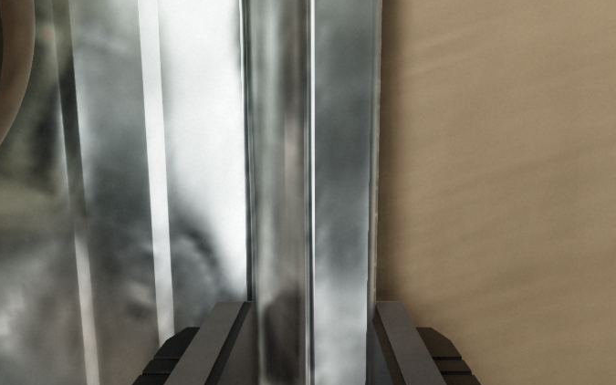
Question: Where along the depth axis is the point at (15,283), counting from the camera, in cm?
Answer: 8.4 cm

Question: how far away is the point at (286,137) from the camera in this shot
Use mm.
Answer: 69 mm

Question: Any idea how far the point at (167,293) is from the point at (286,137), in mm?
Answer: 41 mm

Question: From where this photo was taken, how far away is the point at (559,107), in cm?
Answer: 8.5 cm

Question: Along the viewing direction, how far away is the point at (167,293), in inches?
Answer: 3.3 in

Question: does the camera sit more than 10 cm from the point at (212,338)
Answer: no

